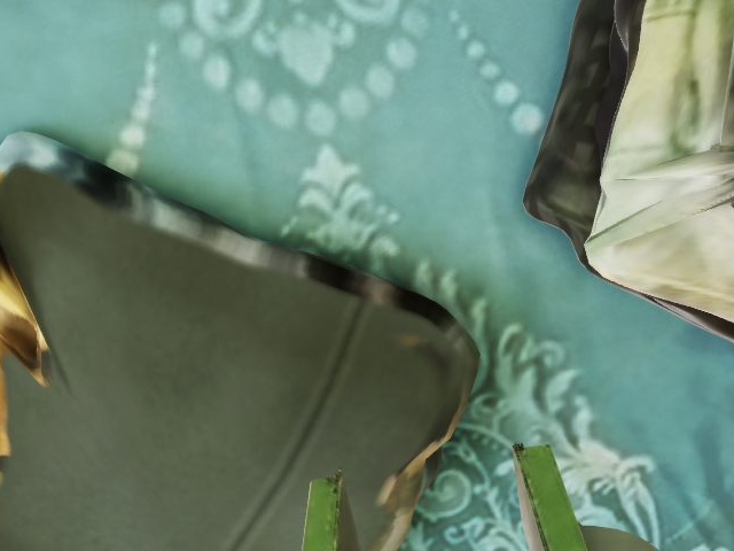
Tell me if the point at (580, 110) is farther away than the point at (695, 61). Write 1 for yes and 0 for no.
1

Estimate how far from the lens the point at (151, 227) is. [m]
0.378

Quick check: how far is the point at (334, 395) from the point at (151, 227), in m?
0.129

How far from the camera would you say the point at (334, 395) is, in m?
0.378

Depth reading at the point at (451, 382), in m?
0.388

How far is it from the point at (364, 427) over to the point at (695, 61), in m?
0.231

